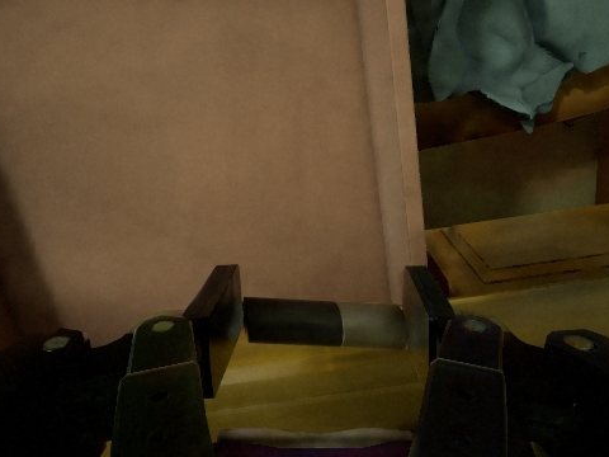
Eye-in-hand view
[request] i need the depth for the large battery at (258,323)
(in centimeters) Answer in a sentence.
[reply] The distance between the lens and the large battery at (258,323) is 13.0 centimetres.
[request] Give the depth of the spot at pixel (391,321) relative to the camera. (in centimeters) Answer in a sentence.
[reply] The spot at pixel (391,321) appears at a camera distance of 12.8 centimetres.
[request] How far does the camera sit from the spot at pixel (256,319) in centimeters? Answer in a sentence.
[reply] The depth of the spot at pixel (256,319) is 13.0 centimetres.
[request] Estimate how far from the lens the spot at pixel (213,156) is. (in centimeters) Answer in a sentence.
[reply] The z-distance from the camera to the spot at pixel (213,156) is 33.4 centimetres.
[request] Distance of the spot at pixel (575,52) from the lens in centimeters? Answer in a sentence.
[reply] Judging by eye, the spot at pixel (575,52) is 41.7 centimetres from the camera.
